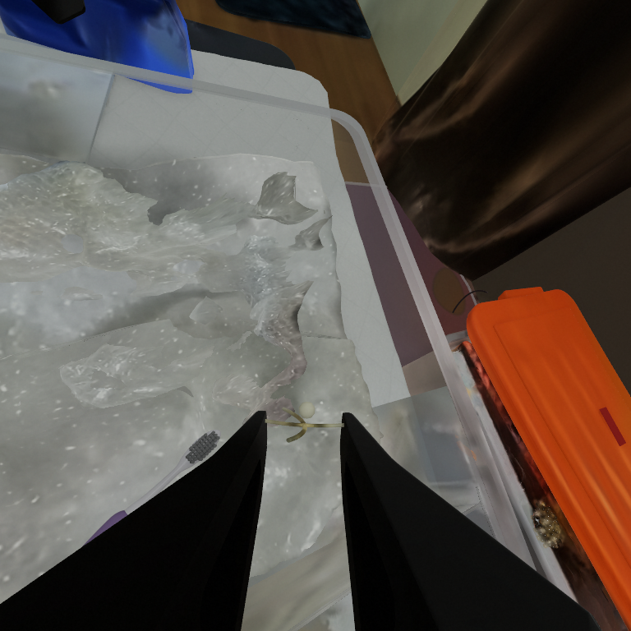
Input: Checking: how far is the small off-white disc at (309, 412) from my camera right now in inches?
Output: 4.1
Input: Tell me the distance from the viewpoint to the surface at (613, 393). Give it in inches.
Output: 24.1
Input: What is the true 3D distance from the surface at (572, 352) to the surface at (209, 476) in inches?
Output: 28.3
Input: In three-dimensional space, how far apart are the small off-white disc at (309, 412) and the surface at (613, 393) in inches?
Output: 29.2
Input: Depth of the surface at (57, 587) from the viewer in inches?
Output: 1.6
Input: In this picture, how far from the camera is the surface at (209, 476) in inches?
Output: 2.7
